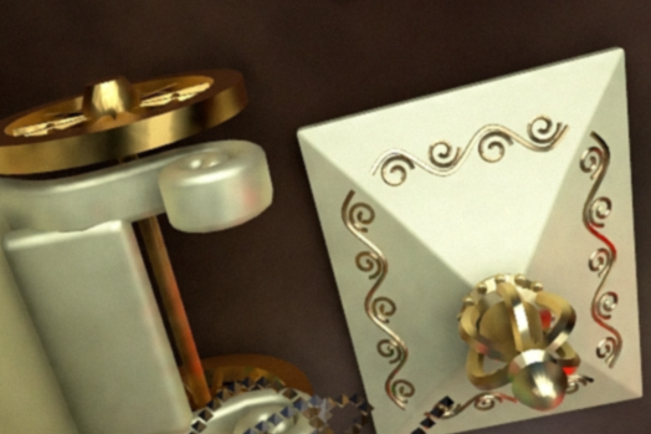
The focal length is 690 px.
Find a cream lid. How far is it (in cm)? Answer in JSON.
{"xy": [501, 291], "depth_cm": 14.7}
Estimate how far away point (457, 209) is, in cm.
16.2
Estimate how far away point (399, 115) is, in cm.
16.1
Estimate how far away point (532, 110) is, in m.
0.158
